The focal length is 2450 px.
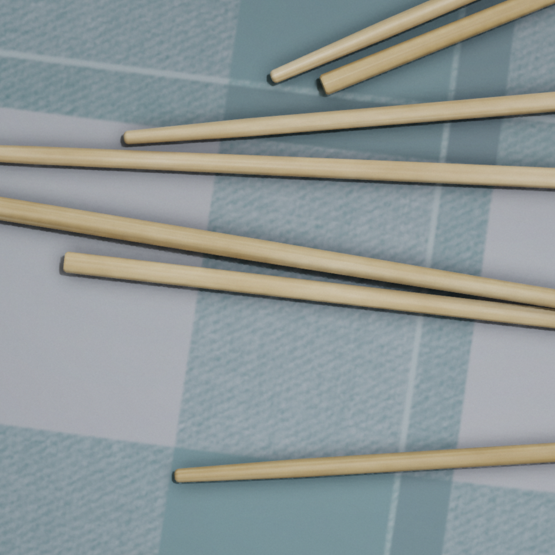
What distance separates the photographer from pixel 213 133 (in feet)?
2.002

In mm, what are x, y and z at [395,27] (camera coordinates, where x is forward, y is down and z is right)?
(612, -62, 30)

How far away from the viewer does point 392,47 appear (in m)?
0.612

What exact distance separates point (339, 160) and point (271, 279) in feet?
0.112

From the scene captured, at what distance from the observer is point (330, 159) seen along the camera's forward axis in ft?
2.001

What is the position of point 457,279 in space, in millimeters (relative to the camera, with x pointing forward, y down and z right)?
(603, 1, 44)

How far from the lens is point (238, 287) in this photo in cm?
60.7

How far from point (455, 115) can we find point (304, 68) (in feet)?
0.130

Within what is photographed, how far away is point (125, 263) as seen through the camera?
60.7 cm

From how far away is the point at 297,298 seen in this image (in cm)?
60.9

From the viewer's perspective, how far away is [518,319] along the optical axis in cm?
60.6

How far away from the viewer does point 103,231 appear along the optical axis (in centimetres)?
60.7

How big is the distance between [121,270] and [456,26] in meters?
0.103

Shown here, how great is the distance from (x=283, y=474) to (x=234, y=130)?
86 mm
